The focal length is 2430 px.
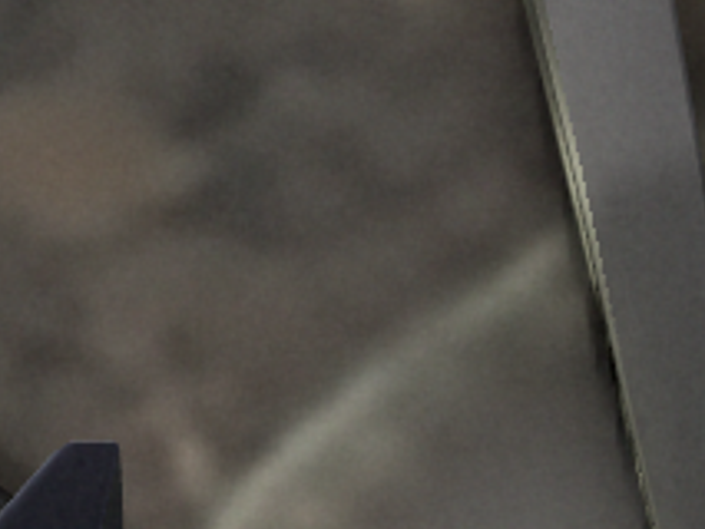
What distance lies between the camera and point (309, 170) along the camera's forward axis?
17.6 cm

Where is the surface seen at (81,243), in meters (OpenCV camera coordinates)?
(-0.020, -0.002, 0.176)

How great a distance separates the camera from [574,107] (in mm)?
168

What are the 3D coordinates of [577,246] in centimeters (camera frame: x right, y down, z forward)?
(1.6, -0.1, 17.7)

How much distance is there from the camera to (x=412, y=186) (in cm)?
17.6

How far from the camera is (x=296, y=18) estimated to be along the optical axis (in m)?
0.175

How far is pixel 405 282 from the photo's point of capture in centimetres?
17.7

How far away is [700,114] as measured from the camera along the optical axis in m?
0.176

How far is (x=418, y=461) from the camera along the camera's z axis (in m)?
0.179

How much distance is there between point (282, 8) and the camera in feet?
0.572

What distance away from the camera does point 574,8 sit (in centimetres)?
16.7
